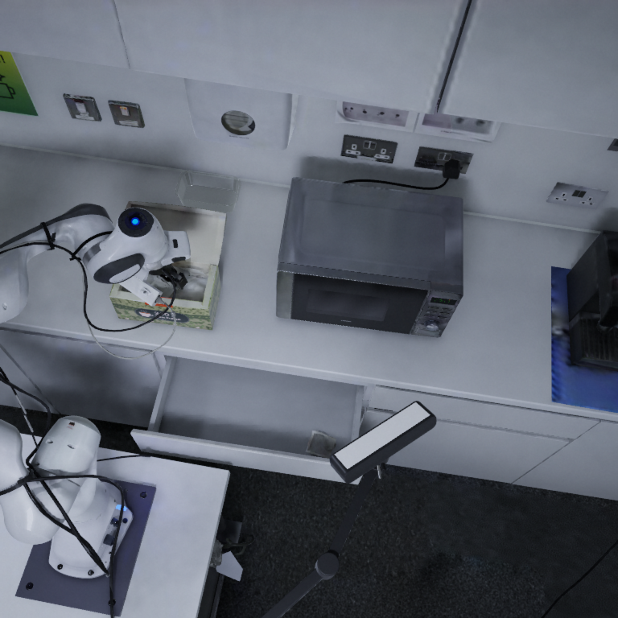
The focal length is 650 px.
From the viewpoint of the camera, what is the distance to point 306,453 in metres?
1.756

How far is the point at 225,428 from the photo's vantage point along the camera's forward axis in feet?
5.828

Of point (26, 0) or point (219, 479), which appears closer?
point (26, 0)

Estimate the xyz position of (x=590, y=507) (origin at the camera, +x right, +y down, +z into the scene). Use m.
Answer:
(1.059, 0.747, 2.434)

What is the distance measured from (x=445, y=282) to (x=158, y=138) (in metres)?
0.919

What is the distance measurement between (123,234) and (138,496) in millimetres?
697

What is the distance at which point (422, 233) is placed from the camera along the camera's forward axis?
1.570 meters

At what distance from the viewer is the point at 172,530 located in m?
1.596

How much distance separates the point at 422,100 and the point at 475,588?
5.840 ft

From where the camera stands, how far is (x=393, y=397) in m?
1.766

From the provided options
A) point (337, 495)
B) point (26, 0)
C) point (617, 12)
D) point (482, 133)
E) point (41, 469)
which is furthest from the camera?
point (337, 495)

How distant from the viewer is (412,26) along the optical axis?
1.077 metres

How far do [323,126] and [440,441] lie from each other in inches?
40.47

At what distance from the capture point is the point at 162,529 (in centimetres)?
159.7

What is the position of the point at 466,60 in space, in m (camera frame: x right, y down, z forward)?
(0.273, -0.431, 1.123)

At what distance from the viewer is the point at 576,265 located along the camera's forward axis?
5.826 ft

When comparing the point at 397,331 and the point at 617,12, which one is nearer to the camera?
the point at 617,12

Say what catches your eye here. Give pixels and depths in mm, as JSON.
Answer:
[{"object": "clear plastic tray", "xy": [212, 195], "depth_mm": 1907}, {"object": "microwave", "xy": [386, 279], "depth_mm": 1504}, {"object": "coffee machine", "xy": [595, 278], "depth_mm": 1640}, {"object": "mat", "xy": [594, 394], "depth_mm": 1673}]
